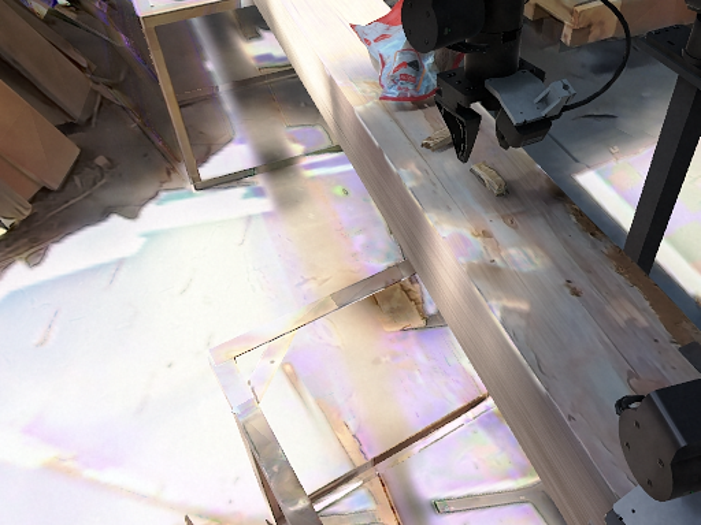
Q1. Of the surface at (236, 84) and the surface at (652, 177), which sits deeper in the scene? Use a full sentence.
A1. Of the surface at (236, 84) and the surface at (652, 177), the one farther from the camera is the surface at (236, 84).

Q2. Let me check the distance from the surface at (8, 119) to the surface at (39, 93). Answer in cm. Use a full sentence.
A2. A straight line from the surface at (8, 119) to the surface at (39, 93) would be 26.9 cm long.

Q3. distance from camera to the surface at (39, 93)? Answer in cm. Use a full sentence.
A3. The distance between the lens and the surface at (39, 93) is 209.0 cm.

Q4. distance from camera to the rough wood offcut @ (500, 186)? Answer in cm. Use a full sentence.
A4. From the viewpoint of this photo, the rough wood offcut @ (500, 186) is 79.1 cm away.

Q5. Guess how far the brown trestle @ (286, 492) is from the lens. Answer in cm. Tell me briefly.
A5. The brown trestle @ (286, 492) is at a depth of 68.9 cm.

